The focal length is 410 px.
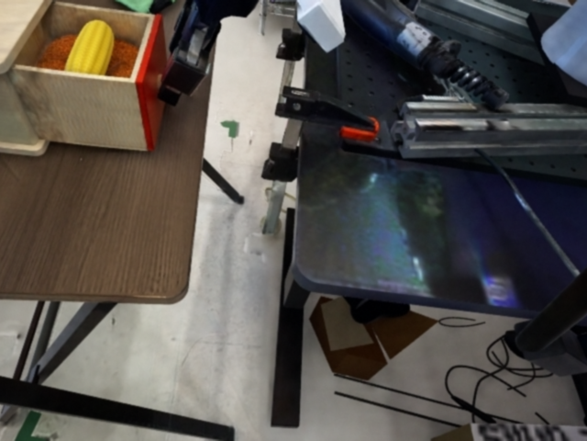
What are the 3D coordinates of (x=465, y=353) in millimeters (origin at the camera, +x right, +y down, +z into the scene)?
(465, 359, 1128)

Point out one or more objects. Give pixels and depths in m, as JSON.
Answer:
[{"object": "yellow toy corn", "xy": [97, 39], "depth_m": 0.397}]

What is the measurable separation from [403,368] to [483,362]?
0.23 metres

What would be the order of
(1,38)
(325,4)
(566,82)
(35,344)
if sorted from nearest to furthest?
(325,4)
(1,38)
(566,82)
(35,344)

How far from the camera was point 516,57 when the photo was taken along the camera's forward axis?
583 mm

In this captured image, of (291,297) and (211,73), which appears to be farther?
(291,297)

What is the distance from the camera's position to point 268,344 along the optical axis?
105.3cm

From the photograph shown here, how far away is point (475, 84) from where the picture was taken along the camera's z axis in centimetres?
43.5

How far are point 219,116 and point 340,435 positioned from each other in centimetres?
110.5

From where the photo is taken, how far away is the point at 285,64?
67.3 centimetres

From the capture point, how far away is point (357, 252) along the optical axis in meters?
0.36

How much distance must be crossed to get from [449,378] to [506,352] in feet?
0.63

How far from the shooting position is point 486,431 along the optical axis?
2.725 ft

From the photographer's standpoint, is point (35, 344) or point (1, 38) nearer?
point (1, 38)

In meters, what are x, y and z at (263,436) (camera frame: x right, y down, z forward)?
(-0.068, 0.488, 0.932)

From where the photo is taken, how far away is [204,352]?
101.7 centimetres

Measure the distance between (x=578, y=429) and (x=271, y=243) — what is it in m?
0.83

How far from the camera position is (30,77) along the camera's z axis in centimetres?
36.0
